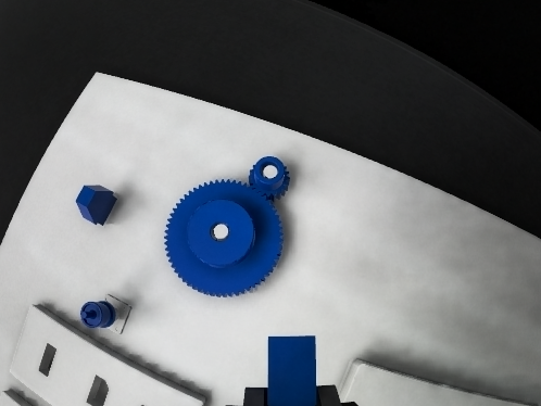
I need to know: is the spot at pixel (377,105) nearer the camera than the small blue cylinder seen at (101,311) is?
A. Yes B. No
B
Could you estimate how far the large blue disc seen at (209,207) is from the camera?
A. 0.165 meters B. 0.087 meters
A
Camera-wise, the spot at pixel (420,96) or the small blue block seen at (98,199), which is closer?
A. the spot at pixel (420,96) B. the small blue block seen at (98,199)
B
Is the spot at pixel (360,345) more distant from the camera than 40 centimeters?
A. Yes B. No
B
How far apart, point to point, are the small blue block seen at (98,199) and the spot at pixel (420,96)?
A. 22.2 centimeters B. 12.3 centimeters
A
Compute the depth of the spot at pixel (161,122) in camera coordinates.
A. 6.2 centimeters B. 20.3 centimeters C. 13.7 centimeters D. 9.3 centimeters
B
